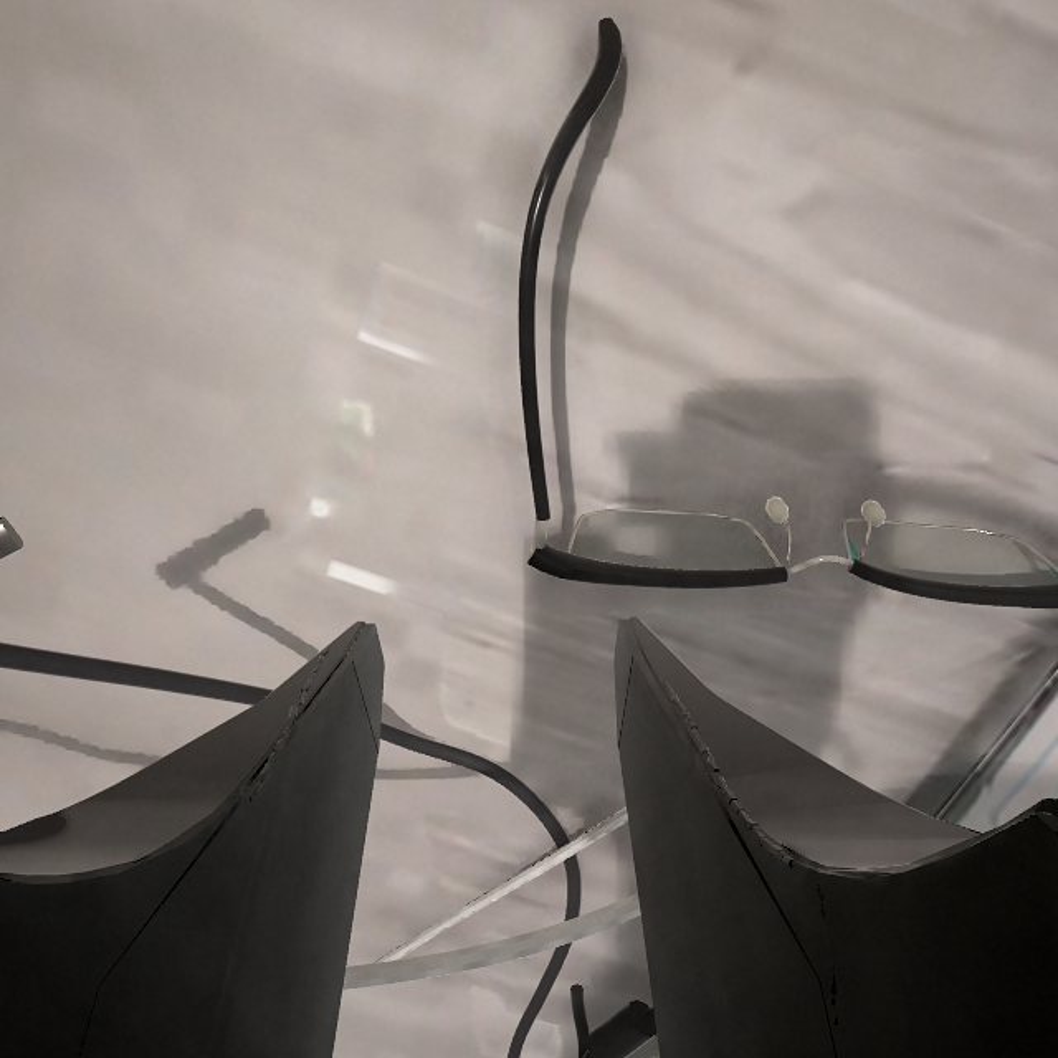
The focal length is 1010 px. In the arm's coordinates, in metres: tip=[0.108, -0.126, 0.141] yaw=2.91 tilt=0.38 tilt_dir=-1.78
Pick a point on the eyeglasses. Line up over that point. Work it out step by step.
Eyeglasses: pixel (1019, 576)
Going straight down, the gripper lands at: (513, 345)
Gap right in the image ≈ 0.123 m
Gap up in the image ≈ -0.050 m
Image right, in the arm's axes = (cos(yaw), sin(yaw)) = (cos(2.91), sin(2.91)) = (-0.973, 0.230)
Image up, in the arm's axes = (-sin(yaw), cos(yaw)) = (-0.230, -0.973)
Move = gap right · image right + gap up · image up = 0.123 · (-0.973, 0.230) + (-0.050) · (-0.230, -0.973) = (-0.108, 0.077) m
Target = tip + move = (0.108, -0.126) + (-0.108, 0.077) = (0.000, -0.049) m
Distance to move = √((-0.108)² + 0.077²) = 0.133 m
Lined up already (within 0.02 m)? 0.133 ≥ 0.02, so no
